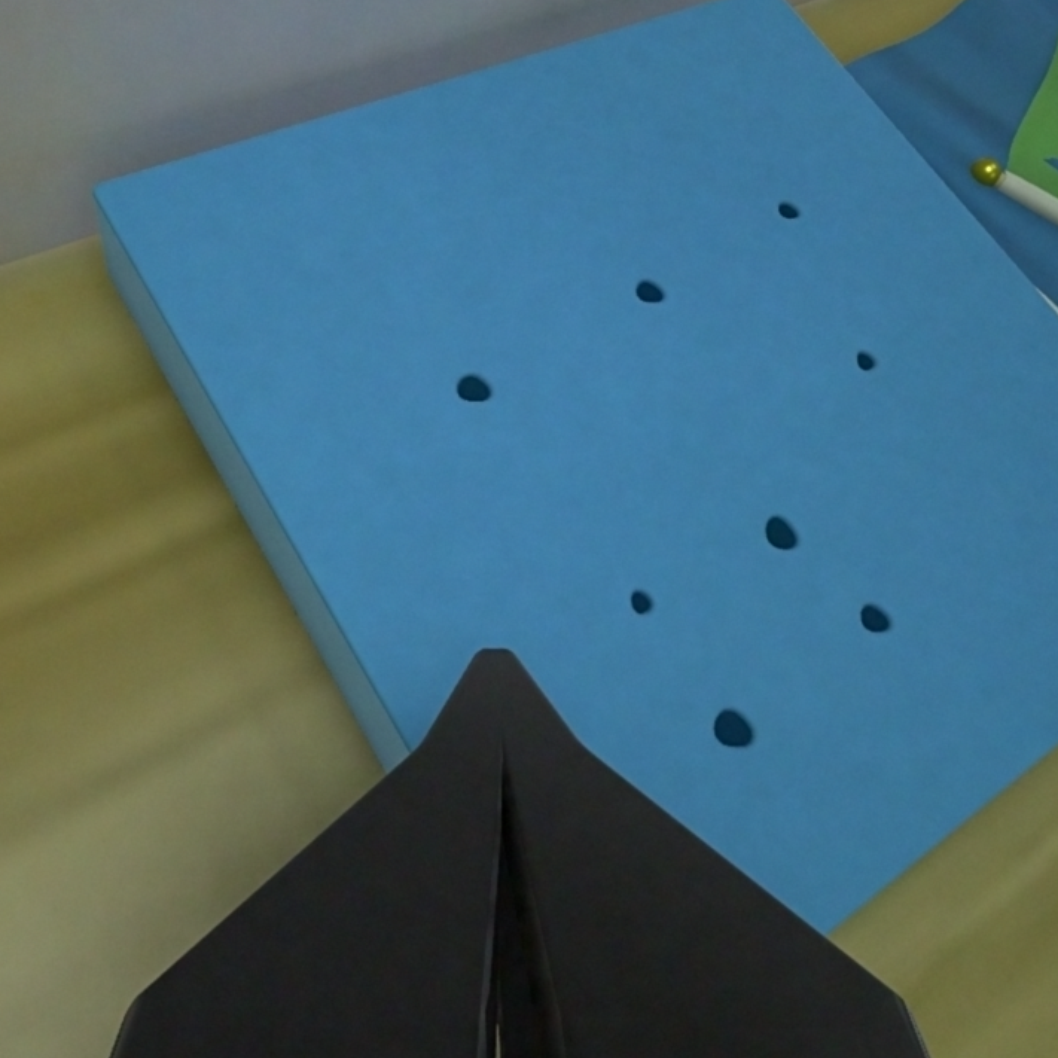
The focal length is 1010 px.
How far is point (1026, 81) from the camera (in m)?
0.331
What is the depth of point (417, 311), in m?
0.210
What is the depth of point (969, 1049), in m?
0.197
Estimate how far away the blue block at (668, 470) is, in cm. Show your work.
Real size ≈ 19.5 cm
Edge pixels: (367, 104), (959, 825)
Size in pixels = √((959 − 367)² + (825 − 104)²) = 933 px
Depth = focal length × real size ÷ size in pixels = 1010 × 19.5 ÷ 933 = 21.1 cm
